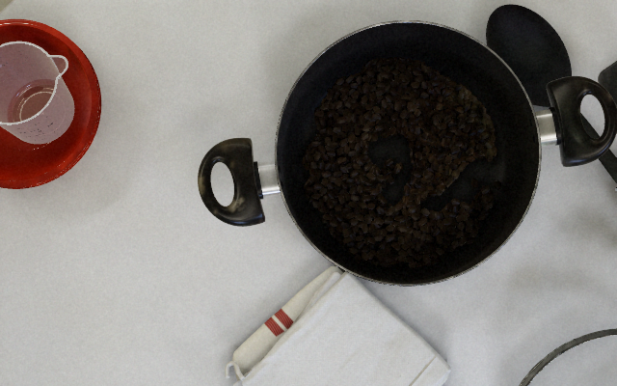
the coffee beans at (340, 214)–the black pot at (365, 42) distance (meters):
0.172
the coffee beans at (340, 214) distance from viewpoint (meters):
1.051
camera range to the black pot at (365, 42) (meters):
1.020
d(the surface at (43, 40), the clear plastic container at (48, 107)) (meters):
0.095
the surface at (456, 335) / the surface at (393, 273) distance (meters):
0.088
